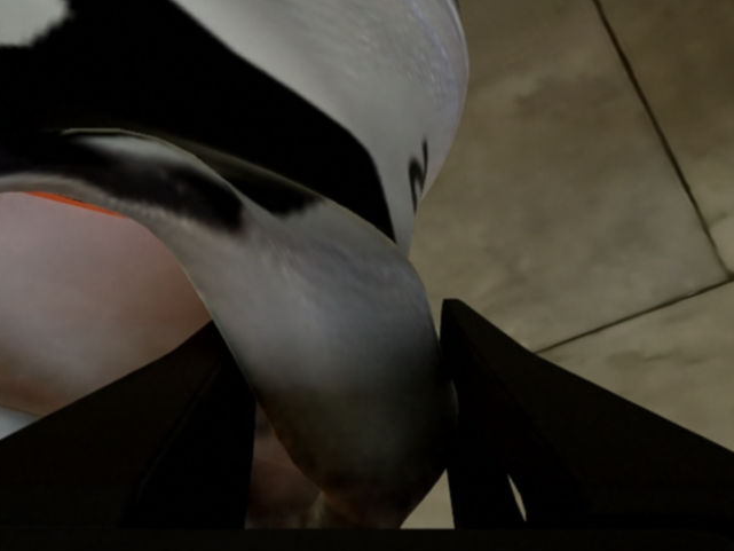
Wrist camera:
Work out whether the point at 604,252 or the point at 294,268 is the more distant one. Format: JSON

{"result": "point at 604,252"}

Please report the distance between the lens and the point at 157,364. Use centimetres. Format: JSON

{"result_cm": 11.1}

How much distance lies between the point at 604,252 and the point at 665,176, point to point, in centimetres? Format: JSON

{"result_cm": 7.1}

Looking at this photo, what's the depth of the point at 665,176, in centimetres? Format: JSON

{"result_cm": 56.1}

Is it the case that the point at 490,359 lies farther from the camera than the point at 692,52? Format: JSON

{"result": false}

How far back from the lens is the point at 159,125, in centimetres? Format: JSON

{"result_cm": 12.3}

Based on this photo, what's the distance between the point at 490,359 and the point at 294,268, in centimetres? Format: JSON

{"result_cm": 2.7}

